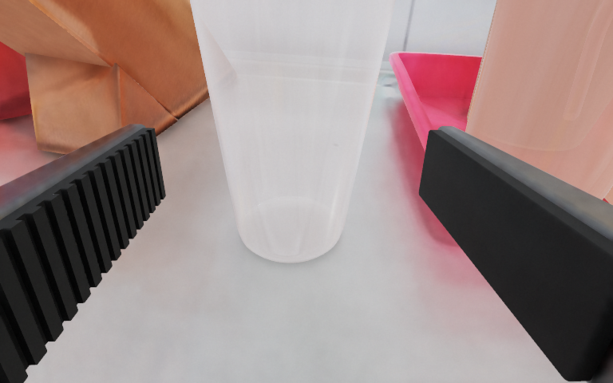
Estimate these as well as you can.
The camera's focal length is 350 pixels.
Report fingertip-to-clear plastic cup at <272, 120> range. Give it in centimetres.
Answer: 1.7
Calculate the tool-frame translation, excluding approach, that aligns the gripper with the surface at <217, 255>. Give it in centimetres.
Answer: left 3.9, down 6.8
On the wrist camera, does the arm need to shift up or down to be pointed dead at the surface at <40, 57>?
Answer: up
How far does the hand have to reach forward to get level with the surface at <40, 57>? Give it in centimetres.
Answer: 14.4
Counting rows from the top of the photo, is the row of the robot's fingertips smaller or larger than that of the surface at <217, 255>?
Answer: smaller
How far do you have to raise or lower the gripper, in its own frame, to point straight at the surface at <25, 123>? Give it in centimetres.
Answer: down 3.5
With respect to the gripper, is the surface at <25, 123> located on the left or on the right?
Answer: left
